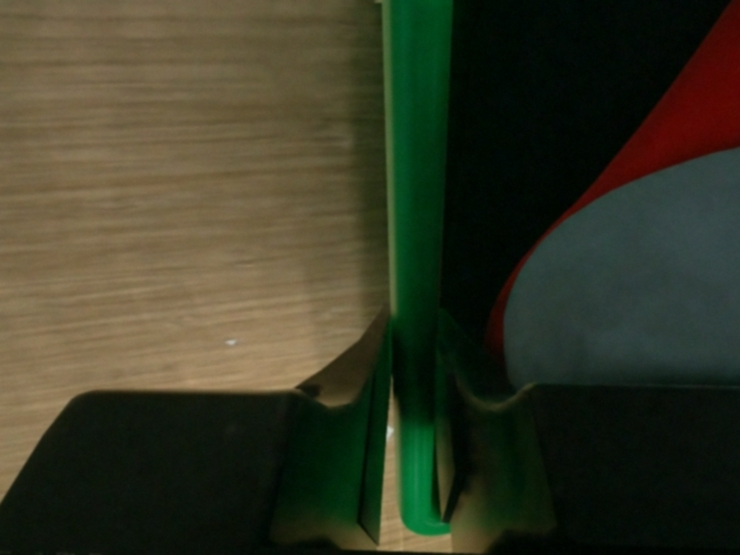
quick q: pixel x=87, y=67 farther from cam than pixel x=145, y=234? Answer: no
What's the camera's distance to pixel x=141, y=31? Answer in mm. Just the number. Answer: 123
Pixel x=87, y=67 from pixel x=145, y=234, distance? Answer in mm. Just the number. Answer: 52
